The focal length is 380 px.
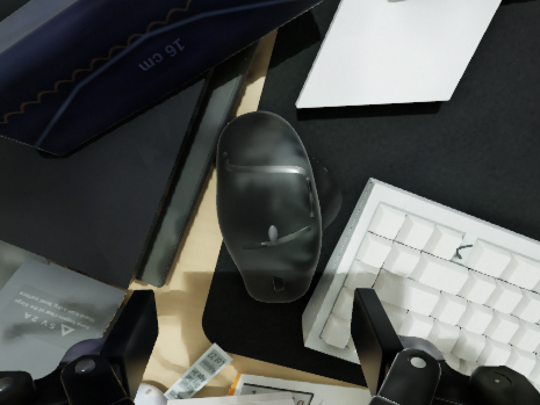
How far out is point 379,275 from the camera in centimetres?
23.9

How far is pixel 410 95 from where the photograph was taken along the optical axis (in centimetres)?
21.3

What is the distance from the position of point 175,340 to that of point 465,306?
21.0 centimetres

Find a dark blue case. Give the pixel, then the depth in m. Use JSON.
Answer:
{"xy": [171, 0], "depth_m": 0.151}

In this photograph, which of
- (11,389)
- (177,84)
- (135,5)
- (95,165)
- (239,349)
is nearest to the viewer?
(11,389)

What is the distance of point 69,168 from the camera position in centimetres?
22.0

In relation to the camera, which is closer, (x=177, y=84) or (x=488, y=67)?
(x=177, y=84)

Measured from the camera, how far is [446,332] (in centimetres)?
24.0

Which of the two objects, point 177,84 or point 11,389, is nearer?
point 11,389

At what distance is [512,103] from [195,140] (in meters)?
0.188

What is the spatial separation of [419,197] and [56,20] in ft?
0.673

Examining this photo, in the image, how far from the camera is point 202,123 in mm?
227

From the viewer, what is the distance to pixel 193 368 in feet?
0.950

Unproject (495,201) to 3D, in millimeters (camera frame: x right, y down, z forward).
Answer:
(145, 0, 250)

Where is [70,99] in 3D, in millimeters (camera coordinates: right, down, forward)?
(-91, -47, 176)

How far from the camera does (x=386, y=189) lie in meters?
0.229

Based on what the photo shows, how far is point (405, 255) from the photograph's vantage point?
0.752 feet

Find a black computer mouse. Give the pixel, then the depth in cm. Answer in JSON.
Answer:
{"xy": [270, 243], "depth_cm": 21.4}

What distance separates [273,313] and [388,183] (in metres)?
0.124
